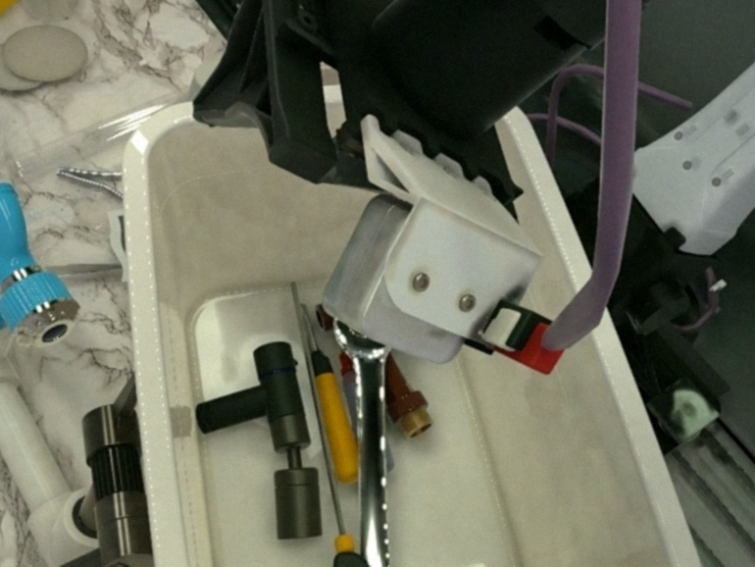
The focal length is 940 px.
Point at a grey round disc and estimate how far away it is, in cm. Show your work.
Pixel: (33, 48)
Edge pixels: (0, 52), (88, 52)
Span in pixels = 88 - 0 = 88 px
True span ~ 6.7 cm
Depth = focal length * true span / span in pixels = 940 * 6.7 / 88 = 71.6 cm
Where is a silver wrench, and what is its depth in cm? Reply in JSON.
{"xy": [370, 546], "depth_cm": 56.2}
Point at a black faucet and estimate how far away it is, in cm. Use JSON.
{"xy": [272, 395], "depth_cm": 58.5}
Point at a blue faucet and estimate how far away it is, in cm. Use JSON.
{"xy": [24, 303], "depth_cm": 50.9}
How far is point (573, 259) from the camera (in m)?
0.497
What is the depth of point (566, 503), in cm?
51.4
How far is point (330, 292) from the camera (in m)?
0.285
